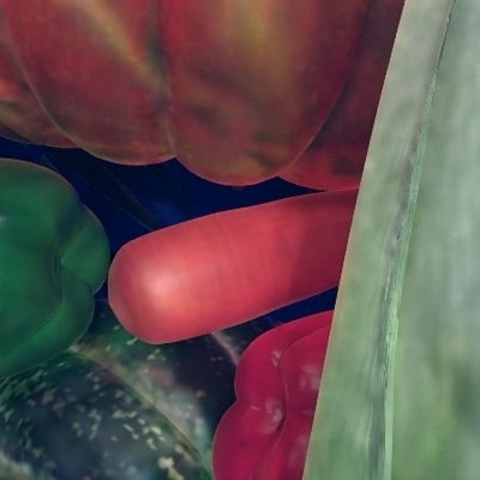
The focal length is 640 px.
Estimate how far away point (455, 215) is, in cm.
9.2
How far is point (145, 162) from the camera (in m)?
0.19
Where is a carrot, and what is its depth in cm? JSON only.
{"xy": [257, 246], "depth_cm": 19.4}
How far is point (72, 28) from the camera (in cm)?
15.3
